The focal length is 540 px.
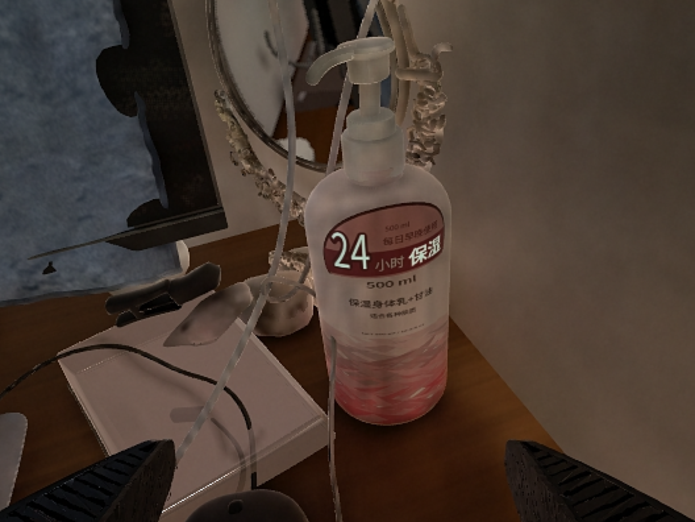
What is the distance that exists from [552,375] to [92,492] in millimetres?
224

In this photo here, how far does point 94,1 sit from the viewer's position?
0.229m

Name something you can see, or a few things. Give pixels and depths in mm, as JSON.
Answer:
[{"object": "white pink pump bottle", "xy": [381, 233], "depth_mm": 212}, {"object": "dark elongated gadget", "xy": [157, 297], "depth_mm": 314}, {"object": "white usb cable", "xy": [333, 344], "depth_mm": 257}]

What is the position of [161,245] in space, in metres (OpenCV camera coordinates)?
(-0.103, -0.008, 0.295)

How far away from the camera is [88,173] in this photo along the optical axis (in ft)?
0.855

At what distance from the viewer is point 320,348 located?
342 mm

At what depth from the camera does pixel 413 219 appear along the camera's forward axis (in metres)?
0.212

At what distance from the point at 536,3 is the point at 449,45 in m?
0.039

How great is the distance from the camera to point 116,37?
0.782 ft

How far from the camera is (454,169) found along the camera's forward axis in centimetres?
30.9

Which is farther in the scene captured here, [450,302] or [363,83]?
[450,302]

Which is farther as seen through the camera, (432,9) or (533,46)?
(432,9)

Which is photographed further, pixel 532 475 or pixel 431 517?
pixel 431 517

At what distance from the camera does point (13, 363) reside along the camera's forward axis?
354 mm

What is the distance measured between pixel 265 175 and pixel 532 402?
227 mm

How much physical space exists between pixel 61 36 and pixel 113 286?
0.125m

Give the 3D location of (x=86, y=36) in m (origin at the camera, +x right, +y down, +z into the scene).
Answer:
(-0.113, -0.097, 0.233)

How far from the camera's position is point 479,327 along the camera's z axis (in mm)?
332
